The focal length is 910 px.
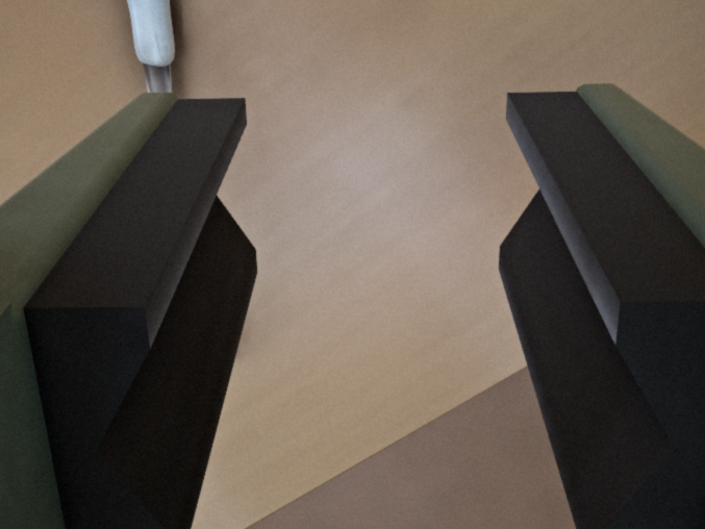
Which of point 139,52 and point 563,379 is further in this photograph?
point 139,52

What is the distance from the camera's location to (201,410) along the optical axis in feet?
0.249

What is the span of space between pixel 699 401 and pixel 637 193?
1.9 cm

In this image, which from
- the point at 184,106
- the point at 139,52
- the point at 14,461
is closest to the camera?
the point at 14,461

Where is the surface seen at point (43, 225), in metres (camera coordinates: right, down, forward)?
(-0.022, -0.003, 0.065)

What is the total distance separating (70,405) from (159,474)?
0.010m

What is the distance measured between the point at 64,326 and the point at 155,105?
0.144 ft

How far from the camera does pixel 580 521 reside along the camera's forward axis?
0.066 m

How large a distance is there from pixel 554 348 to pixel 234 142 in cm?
3.7

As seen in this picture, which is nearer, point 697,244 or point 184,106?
point 697,244

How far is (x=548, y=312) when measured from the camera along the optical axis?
0.283 feet

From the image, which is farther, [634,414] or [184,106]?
[184,106]

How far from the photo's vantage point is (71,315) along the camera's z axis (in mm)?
56

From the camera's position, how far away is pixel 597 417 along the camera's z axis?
69 mm

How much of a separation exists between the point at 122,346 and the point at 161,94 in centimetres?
4.9

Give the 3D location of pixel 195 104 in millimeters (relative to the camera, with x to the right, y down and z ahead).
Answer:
(-17, -17, 98)

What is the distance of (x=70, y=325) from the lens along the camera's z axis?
0.056 metres

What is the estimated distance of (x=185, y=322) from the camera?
0.082 m

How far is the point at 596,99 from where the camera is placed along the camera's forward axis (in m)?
0.093

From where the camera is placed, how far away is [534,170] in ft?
0.272

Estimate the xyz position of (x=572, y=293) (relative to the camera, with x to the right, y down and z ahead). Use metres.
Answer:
(0.020, 0.003, 0.083)

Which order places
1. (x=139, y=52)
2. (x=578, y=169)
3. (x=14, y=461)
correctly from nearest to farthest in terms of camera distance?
(x=14, y=461)
(x=578, y=169)
(x=139, y=52)
